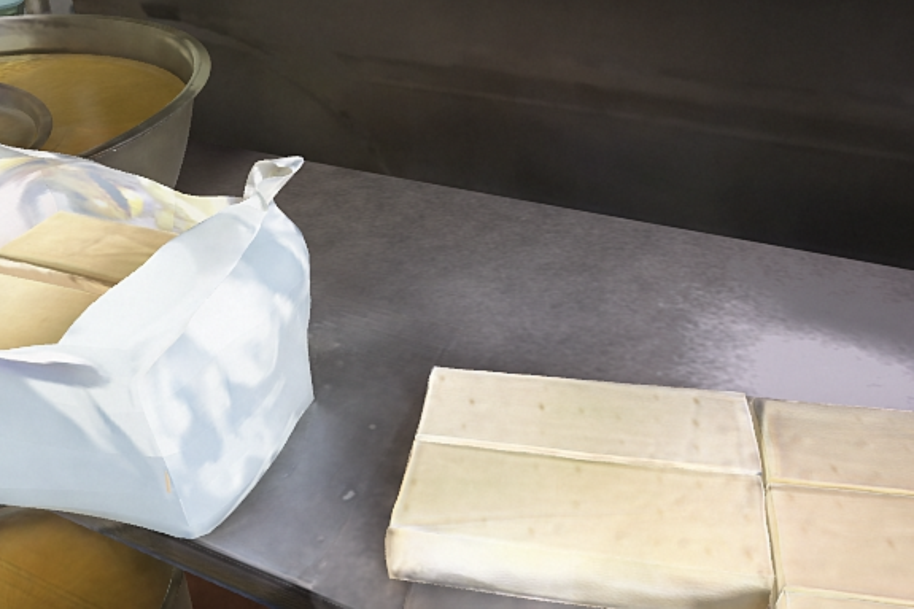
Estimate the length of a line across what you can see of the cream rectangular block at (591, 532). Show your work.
Physical size ≈ 21.8 cm
Edges: (392, 511), (770, 551)
Size in pixels = √((770 − 392)² + (551 − 511)²) = 380 px
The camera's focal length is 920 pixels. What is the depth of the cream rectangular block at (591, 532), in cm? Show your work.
Distance from the camera = focal length × physical size ÷ size in pixels = 920 × 21.8 ÷ 380 = 52.8 cm
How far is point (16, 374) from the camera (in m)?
0.578
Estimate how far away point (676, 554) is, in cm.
52.1
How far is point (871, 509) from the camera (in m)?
0.542
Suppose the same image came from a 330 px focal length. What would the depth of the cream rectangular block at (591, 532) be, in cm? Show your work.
Distance from the camera = focal length × physical size ÷ size in pixels = 330 × 21.8 ÷ 380 = 18.9 cm
